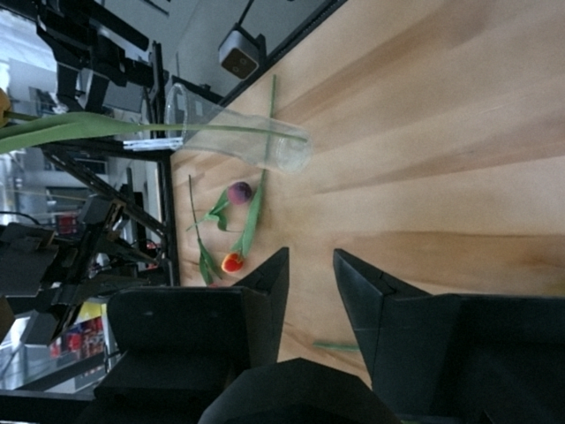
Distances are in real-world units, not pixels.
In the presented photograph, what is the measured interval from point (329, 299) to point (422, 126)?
0.625 feet

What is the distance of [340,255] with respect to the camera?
0.300 feet

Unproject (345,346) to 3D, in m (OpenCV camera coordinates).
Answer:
(0.065, 0.138, 0.192)

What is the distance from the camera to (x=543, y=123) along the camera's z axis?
0.111m

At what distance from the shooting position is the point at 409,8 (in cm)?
15.1

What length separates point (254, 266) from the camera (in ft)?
1.014

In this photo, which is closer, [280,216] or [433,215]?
[433,215]

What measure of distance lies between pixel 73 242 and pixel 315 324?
1.082 feet

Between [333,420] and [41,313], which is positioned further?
[41,313]

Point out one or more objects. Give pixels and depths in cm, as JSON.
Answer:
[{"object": "yellow red tulip flower", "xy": [233, 263], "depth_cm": 31.1}, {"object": "clear vase", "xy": [217, 126], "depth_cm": 14.0}, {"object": "purple tulip flower", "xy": [236, 197], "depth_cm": 27.9}]

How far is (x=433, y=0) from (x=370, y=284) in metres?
0.217

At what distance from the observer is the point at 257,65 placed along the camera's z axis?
25.8 cm

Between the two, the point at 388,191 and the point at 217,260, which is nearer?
the point at 388,191

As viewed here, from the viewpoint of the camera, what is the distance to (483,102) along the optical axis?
0.127 m

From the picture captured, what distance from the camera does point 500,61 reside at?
0.121 m

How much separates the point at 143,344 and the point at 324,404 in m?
0.044

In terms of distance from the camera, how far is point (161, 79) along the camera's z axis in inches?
22.31

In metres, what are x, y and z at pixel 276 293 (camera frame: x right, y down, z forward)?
(-0.002, 0.030, 0.068)
